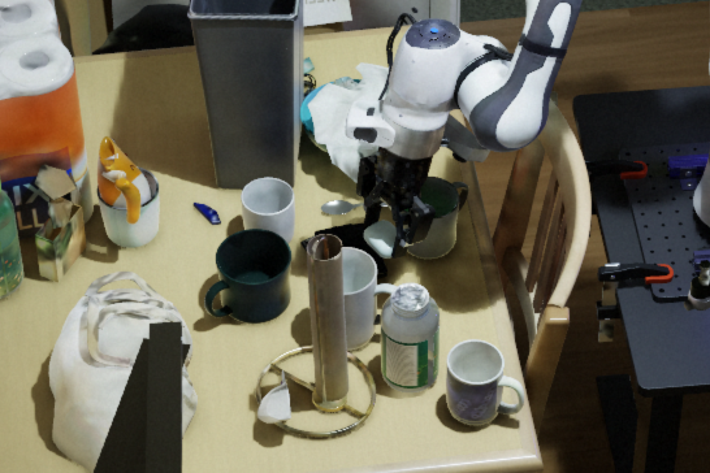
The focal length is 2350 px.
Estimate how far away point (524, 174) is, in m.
3.582
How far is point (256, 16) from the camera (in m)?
3.224
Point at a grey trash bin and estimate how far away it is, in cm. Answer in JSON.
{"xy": [234, 40], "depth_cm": 325.9}
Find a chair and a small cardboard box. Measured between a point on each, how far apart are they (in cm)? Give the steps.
Chair: at (572, 239), depth ≈ 326.8 cm
Small cardboard box: at (65, 217), depth ≈ 333.6 cm
Difference in the image plane ≈ 71.5 cm
Depth difference = 333.6 − 326.8 = 6.8 cm
Distance = √(difference in the image plane² + depth difference²) = √(71.5² + 6.8²) = 71.8 cm
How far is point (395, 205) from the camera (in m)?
3.185
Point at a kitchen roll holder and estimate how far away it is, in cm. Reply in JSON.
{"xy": [330, 404], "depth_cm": 317.3}
